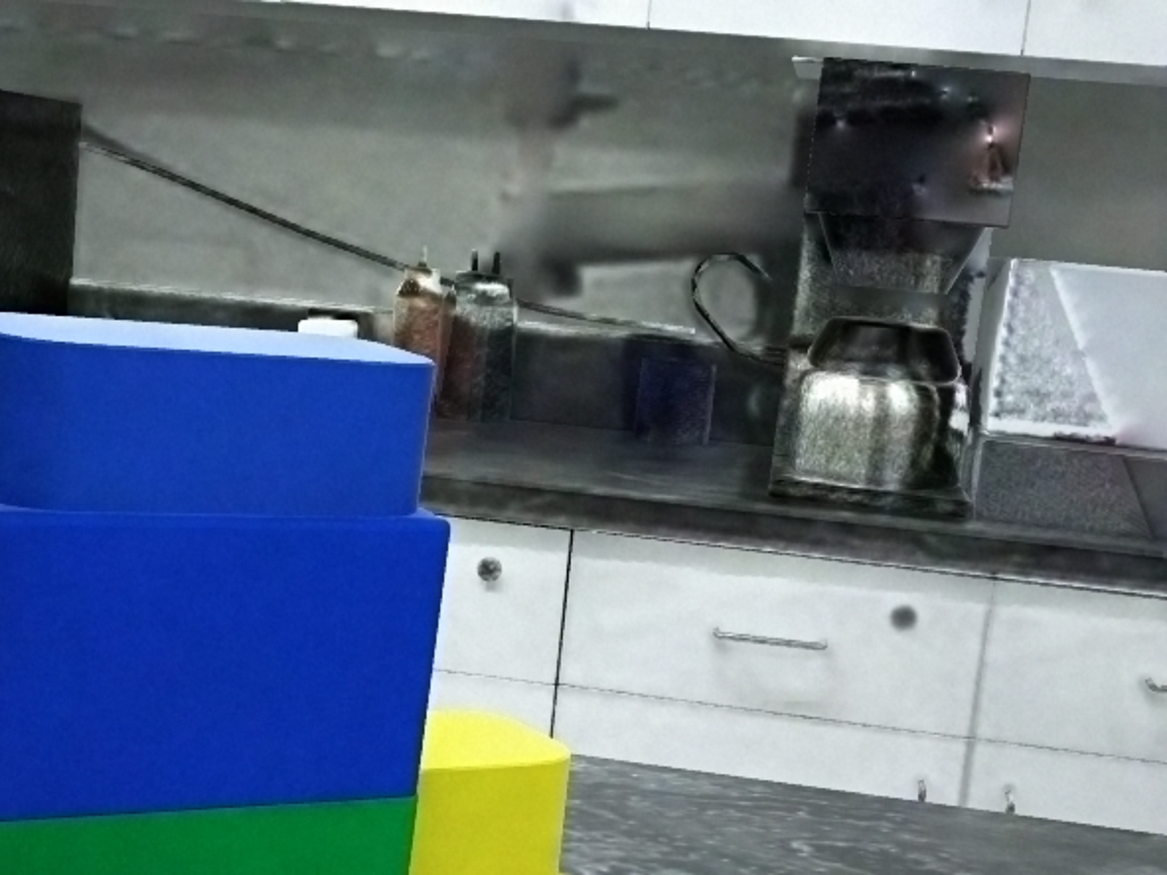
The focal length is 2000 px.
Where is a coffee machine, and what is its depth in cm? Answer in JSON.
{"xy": [915, 239], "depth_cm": 199.5}
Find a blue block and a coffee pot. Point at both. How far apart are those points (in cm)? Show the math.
Blue block: at (291, 623), depth ≈ 25.4 cm
Coffee pot: at (855, 392), depth ≈ 200.9 cm
Gap across the image ≈ 49.8 cm
Depth gap = 200.9 − 25.4 = 175.5 cm
Straight-line distance = √(gap across the image² + depth gap²) = √(49.8² + 175.5²) = 182.4 cm
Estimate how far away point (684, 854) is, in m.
0.440
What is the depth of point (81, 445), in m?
0.236
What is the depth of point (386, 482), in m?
0.257
